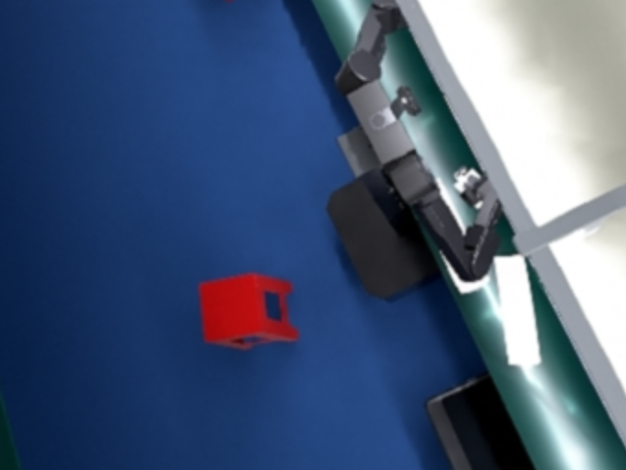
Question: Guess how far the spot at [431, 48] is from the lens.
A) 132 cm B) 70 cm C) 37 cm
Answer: A

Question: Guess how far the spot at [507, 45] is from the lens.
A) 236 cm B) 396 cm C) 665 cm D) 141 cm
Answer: D

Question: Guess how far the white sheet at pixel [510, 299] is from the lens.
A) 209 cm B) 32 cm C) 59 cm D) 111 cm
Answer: A

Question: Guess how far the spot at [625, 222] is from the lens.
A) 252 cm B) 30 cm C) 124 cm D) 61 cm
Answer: C

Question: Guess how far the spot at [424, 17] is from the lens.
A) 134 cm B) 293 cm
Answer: A

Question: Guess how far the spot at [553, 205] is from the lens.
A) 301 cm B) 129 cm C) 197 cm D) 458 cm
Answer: B

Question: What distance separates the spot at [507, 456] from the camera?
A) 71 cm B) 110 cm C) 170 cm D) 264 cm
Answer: D

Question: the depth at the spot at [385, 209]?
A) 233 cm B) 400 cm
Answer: A

